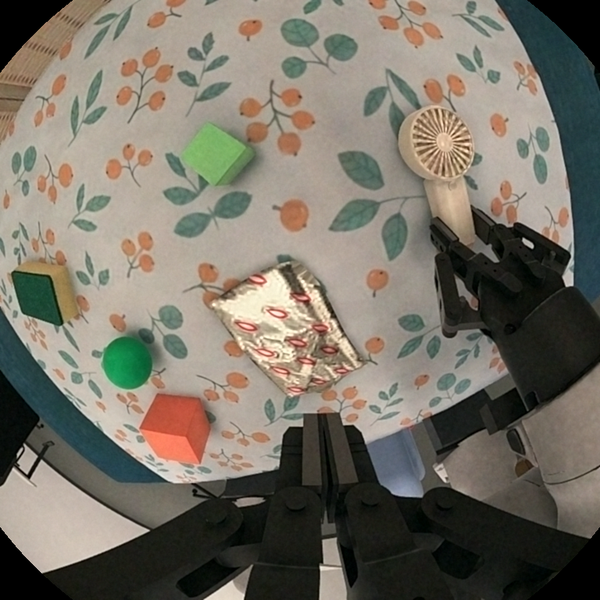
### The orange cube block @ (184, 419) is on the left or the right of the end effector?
left

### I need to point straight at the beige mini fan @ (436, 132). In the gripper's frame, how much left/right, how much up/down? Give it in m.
right by 0.098 meters, then up by 0.167 meters

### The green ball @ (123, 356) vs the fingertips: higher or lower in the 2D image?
higher

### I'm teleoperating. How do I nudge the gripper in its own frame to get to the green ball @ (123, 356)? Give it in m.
left by 0.195 meters, then down by 0.033 meters, then forward by 0.135 meters

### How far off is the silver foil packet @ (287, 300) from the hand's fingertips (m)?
~0.168 meters

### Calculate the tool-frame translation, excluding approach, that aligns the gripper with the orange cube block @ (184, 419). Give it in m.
left by 0.150 meters, then down by 0.127 meters

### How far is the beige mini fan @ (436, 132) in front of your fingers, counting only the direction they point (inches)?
~3.9 inches

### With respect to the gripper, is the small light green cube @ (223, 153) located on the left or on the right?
left

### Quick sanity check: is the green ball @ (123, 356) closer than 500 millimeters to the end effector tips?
yes

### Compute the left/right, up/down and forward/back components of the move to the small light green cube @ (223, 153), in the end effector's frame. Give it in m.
left by 0.061 meters, then up by 0.140 meters, then forward by 0.098 meters

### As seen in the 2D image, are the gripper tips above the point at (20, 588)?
yes

